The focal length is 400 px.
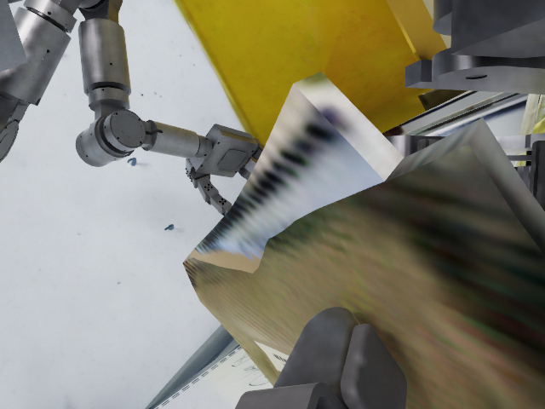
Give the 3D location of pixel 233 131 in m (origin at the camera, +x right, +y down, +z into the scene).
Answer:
(-0.074, -0.140, 0.760)

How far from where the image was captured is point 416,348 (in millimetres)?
86

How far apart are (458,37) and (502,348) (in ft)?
0.164

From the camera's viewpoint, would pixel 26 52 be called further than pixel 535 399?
Yes

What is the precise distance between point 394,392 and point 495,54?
6.5cm

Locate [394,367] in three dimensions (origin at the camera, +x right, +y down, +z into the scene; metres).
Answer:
(0.026, 0.035, 0.085)

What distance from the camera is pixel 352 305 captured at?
98mm

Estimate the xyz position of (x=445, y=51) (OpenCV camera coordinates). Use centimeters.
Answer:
(2.5, -2.2, 5.7)

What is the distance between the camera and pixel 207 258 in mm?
196

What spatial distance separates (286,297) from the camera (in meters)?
0.136

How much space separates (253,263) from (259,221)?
3.7 cm

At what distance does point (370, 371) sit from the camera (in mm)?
76

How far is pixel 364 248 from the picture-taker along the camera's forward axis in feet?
0.261

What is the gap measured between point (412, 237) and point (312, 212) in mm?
27

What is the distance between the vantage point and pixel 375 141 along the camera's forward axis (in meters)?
0.065

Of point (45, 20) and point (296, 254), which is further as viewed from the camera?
point (45, 20)

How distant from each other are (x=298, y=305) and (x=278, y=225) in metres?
0.036

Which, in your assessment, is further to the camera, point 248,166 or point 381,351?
point 248,166

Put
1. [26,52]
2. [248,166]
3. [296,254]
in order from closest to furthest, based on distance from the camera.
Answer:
[296,254]
[26,52]
[248,166]

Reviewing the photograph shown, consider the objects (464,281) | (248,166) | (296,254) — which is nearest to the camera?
(464,281)

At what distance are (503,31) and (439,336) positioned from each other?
0.056 m

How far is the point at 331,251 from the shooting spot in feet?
0.298

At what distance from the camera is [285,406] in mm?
66
